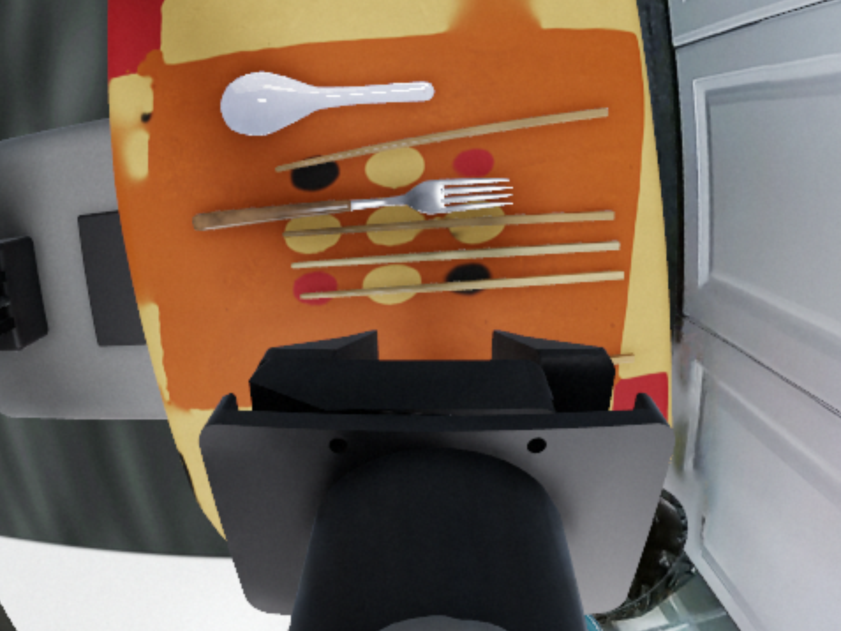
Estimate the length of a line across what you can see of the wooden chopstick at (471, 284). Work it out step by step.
Real size: about 23.2 cm
Edges: (300, 296), (623, 274)
Size in the image = sqrt((623 - 300)^2 + (296 - 274)^2) = 324 px
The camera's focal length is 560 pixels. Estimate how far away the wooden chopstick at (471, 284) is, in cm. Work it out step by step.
Depth = focal length * real size / size in the image = 560 * 23.2 / 324 = 40.1 cm
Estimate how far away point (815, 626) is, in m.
0.481
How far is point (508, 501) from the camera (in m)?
0.098
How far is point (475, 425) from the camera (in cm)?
10.9
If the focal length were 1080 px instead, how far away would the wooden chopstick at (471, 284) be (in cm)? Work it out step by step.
Depth = focal length * real size / size in the image = 1080 * 23.2 / 324 = 77.3 cm
